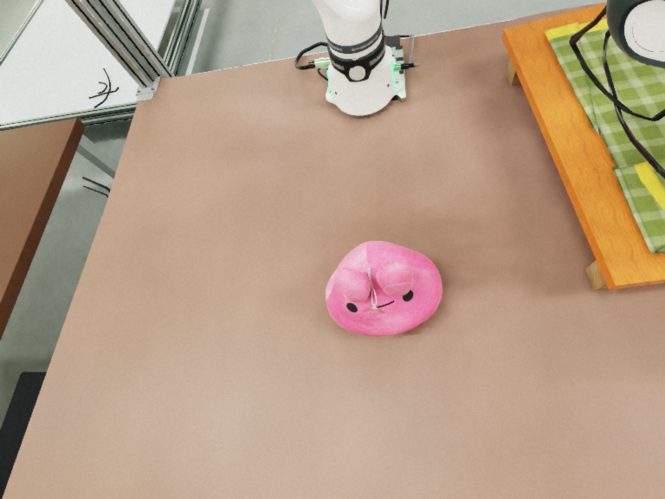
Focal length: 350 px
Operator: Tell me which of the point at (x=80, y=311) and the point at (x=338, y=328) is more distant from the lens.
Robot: point at (x=80, y=311)
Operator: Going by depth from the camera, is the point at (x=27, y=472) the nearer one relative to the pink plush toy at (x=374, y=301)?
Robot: No
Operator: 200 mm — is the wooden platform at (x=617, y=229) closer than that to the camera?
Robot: No
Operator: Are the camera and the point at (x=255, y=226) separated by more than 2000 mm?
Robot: No
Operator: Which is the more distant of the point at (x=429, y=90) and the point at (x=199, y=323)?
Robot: point at (x=429, y=90)
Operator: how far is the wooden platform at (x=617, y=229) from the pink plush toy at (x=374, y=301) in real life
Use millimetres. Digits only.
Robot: 374
